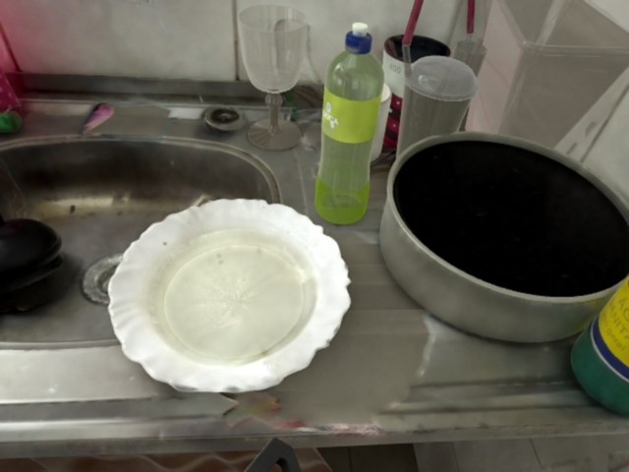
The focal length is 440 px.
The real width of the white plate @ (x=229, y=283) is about 22 centimetres.
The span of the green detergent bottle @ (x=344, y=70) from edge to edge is 6 centimetres.
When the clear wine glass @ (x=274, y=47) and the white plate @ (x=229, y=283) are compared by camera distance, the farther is the clear wine glass.
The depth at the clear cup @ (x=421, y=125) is 54 centimetres.
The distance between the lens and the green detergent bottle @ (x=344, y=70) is 41 centimetres.
